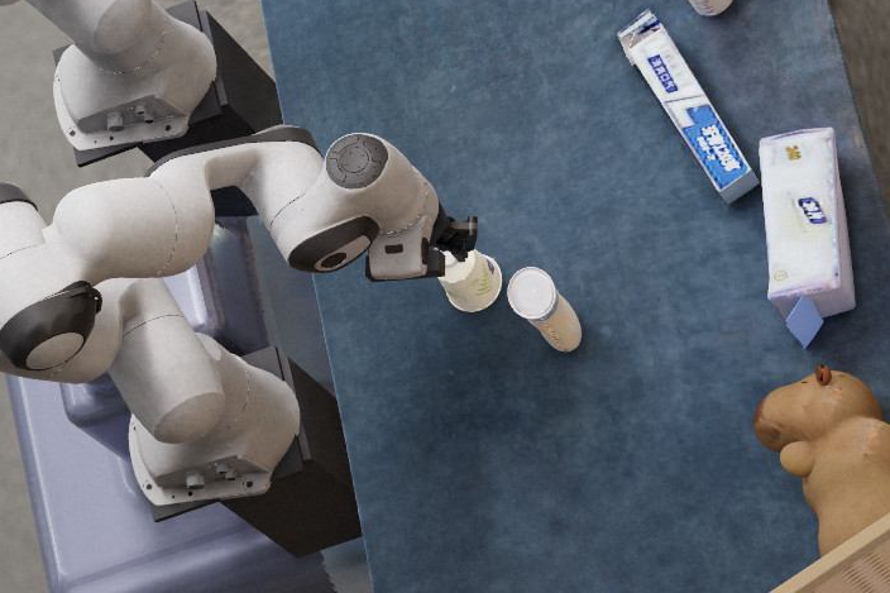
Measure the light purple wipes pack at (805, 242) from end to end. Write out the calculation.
True span ~ 24.4 cm
Opposite edges: (794, 131), (815, 334)
Span in the image = sqrt((815 - 794)**2 + (334 - 131)**2) = 204 px
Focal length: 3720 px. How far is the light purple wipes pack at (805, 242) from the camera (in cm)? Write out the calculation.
Depth = focal length * true span / span in the image = 3720 * 24.4 / 204 = 444.9 cm
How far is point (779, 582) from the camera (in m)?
4.36
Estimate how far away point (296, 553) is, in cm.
489.7
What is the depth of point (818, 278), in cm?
434.9
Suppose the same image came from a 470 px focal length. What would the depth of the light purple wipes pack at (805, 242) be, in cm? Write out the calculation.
Depth = focal length * true span / span in the image = 470 * 24.4 / 204 = 56.2 cm
